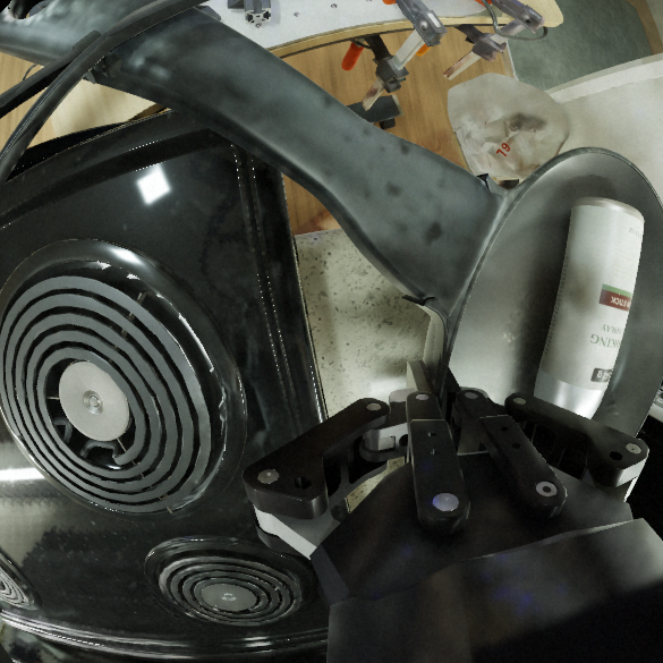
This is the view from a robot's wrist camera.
[INFO] range to the cooking spray can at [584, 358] from gripper tips: 10.6 centimetres
